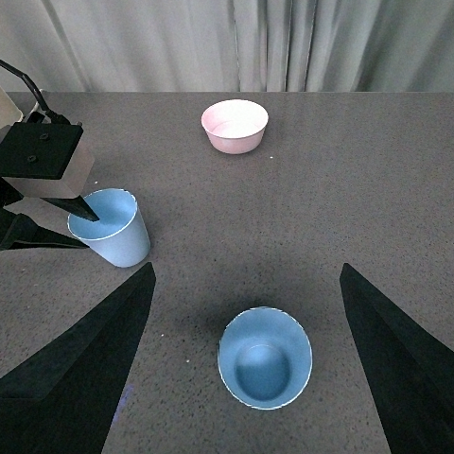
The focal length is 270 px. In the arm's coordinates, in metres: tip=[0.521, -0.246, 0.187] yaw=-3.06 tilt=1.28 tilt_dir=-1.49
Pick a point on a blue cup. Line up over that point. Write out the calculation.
Blue cup: pixel (271, 344)
Going straight down, the gripper lands at: (252, 366)
Gap right in the picture ≈ 0.021 m
Gap up in the picture ≈ 0.021 m
Picture right, in the arm's axes = (cos(yaw), sin(yaw)) = (cos(-3.06), sin(-3.06)) = (-0.997, -0.082)
Picture up, in the arm's axes = (-sin(yaw), cos(yaw)) = (0.082, -0.997)
Move = gap right × picture right + gap up × picture up = 0.021 × (-0.997, -0.082) + 0.021 × (0.082, -0.997) = (-0.019, -0.023) m
Target = tip + move = (0.521, -0.246) + (-0.019, -0.023) = (0.502, -0.269) m
Length of the move = √((-0.019)² + (-0.023)²) = 0.030 m
Lined up to begin with (within 0.02 m)? 0.030 ≥ 0.02, so no
